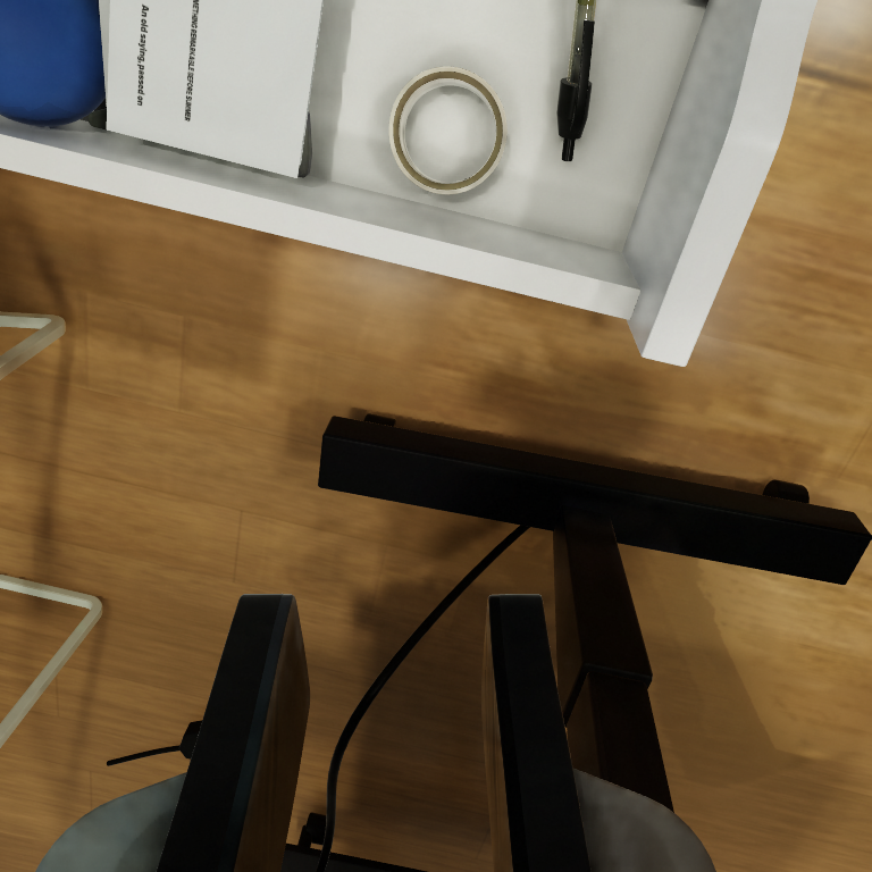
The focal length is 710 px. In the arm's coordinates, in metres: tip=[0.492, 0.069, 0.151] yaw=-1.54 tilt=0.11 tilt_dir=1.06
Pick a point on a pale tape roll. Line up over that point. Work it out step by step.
Pale tape roll: pixel (399, 148)
Spot straight below the gripper: (470, 264)
Gap right in the image ≈ -0.032 m
Gap up in the image ≈ 0.037 m
Image right, in the arm's axes = (cos(yaw), sin(yaw)) = (cos(-1.54), sin(-1.54)) = (0.031, -1.000)
Image up, in the arm's axes = (-sin(yaw), cos(yaw)) = (1.000, 0.031)
Move = gap right * image right + gap up * image up = -0.032 * (0.031, -1.000) + 0.037 * (1.000, 0.031) = (0.036, 0.033) m
Goal = tip + move = (0.492, 0.069) + (0.036, 0.033) = (0.528, 0.102) m
Distance to move = sqrt(0.036^2 + 0.033^2) = 0.049 m
Lined up to begin with (within 0.02 m)? 0.049 >= 0.02, so no
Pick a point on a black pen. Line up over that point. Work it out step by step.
Black pen: pixel (569, 127)
Spot straight below the gripper: (470, 264)
Gap right in the image ≈ 0.037 m
Gap up in the image ≈ 0.044 m
Image right, in the arm's axes = (cos(yaw), sin(yaw)) = (cos(-1.54), sin(-1.54)) = (0.031, -1.000)
Image up, in the arm's axes = (-sin(yaw), cos(yaw)) = (1.000, 0.031)
Move = gap right * image right + gap up * image up = 0.037 * (0.031, -1.000) + 0.044 * (1.000, 0.031) = (0.045, -0.036) m
Goal = tip + move = (0.492, 0.069) + (0.045, -0.036) = (0.537, 0.033) m
Distance to move = sqrt(0.045^2 + (-0.036)^2) = 0.058 m
Lined up to begin with (within 0.02 m)? 0.058 >= 0.02, so no
